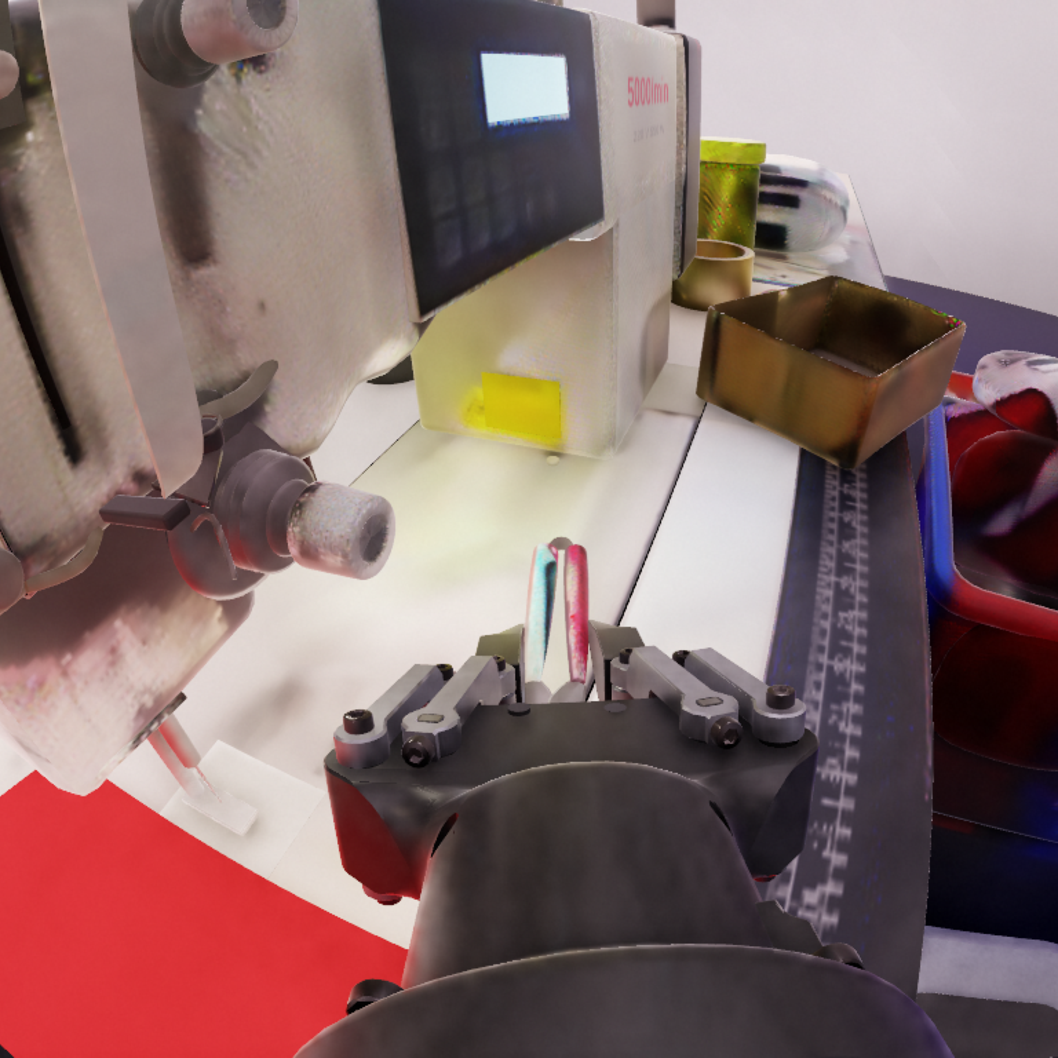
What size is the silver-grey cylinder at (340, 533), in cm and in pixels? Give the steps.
True size ≈ 1.6 cm
Edge pixels: (330, 574), (352, 487)
Size in pixels = √((352 - 330)² + (574 - 487)²) = 90 px
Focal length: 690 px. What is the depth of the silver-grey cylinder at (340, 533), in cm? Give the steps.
Depth = focal length · true size / size in pixels = 690 · 1.6 / 90 = 12.3 cm
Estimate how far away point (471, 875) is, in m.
0.073
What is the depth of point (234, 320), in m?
0.117
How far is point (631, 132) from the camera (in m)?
0.280
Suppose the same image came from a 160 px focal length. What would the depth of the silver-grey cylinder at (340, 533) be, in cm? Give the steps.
Depth = focal length · true size / size in pixels = 160 · 1.6 / 90 = 2.8 cm
